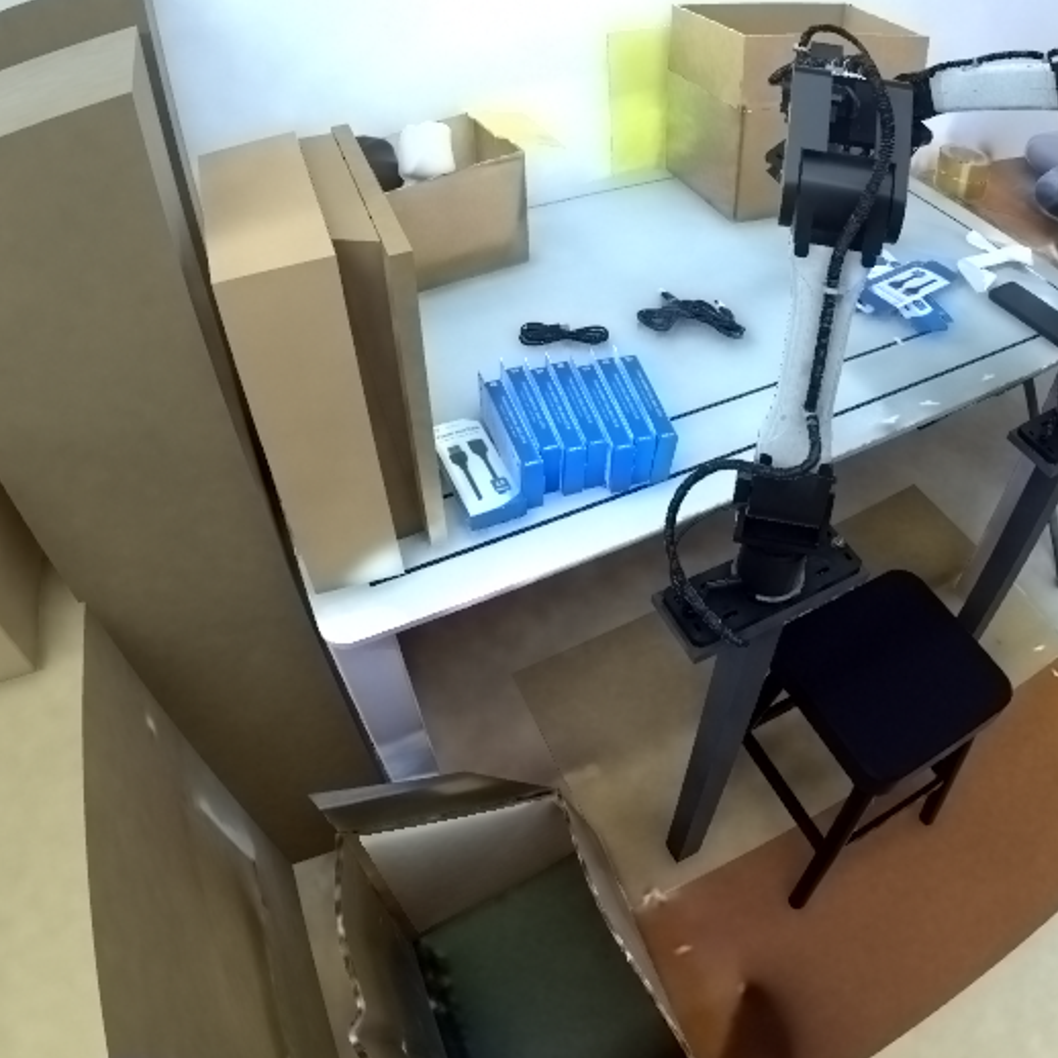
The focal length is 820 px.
Looking at the cardboard box seen at (331, 466), how wide is it?
0.093 meters
nearer the camera? the cardboard box seen at (331, 466) or the stool seen at (938, 689)
The cardboard box
Estimate the camera's range to the open cardboard box seen at (460, 869).
1.075 meters
